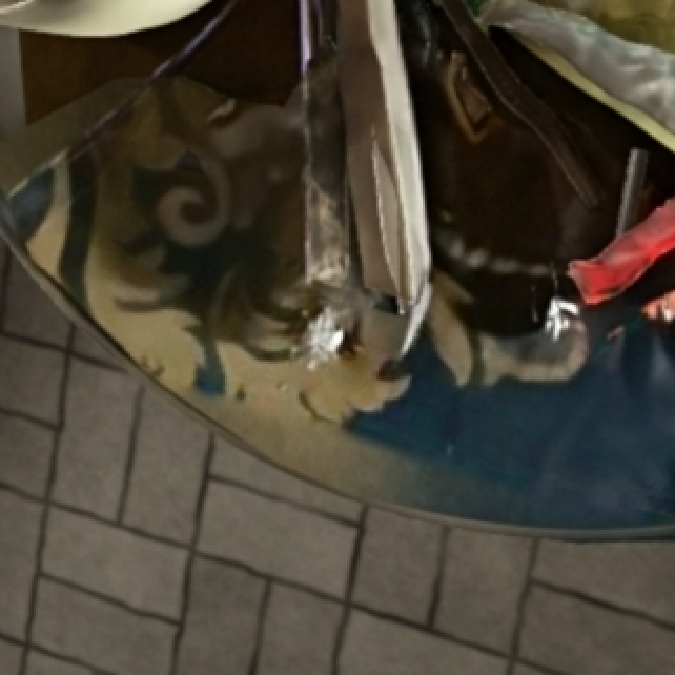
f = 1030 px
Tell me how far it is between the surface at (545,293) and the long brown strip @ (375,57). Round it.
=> Approximately 12 cm
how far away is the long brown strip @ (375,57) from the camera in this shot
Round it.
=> Approximately 39 cm
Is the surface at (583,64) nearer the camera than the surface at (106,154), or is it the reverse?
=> The surface at (583,64)
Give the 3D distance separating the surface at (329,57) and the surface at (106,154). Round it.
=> Approximately 11 cm
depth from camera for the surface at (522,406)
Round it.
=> Approximately 42 cm
